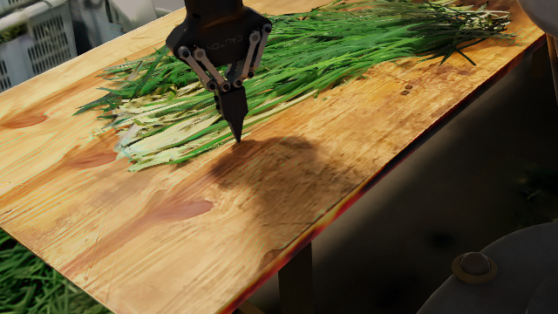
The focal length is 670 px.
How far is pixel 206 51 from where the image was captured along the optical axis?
58.3 cm

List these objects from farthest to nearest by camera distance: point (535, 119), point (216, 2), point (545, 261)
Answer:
1. point (535, 119)
2. point (545, 261)
3. point (216, 2)

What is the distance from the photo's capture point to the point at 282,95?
716 mm

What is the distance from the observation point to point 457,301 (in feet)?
2.993

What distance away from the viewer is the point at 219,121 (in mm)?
681

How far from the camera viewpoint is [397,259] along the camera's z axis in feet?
4.481

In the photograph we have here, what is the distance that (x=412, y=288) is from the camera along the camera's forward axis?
1296 mm

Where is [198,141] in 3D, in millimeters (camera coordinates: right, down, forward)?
(-80, -15, 663)

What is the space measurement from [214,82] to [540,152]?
124.0 centimetres

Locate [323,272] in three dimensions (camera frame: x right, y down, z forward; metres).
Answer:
(0.089, 0.233, 1.354)

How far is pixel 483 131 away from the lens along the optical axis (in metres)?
1.726

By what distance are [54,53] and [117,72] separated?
3.799 feet

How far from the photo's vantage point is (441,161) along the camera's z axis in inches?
64.26

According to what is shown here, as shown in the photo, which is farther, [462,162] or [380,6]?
[462,162]

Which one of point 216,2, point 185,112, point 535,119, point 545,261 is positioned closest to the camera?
point 216,2

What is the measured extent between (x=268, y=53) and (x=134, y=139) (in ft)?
0.645

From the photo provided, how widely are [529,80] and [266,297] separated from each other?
1.079m

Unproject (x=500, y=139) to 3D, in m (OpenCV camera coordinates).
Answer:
(0.555, -0.043, 1.687)

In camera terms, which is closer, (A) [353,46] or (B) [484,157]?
(A) [353,46]

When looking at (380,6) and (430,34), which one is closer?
(430,34)

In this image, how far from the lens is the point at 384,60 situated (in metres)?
0.767

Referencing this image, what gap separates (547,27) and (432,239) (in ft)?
2.947

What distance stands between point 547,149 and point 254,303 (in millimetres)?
832
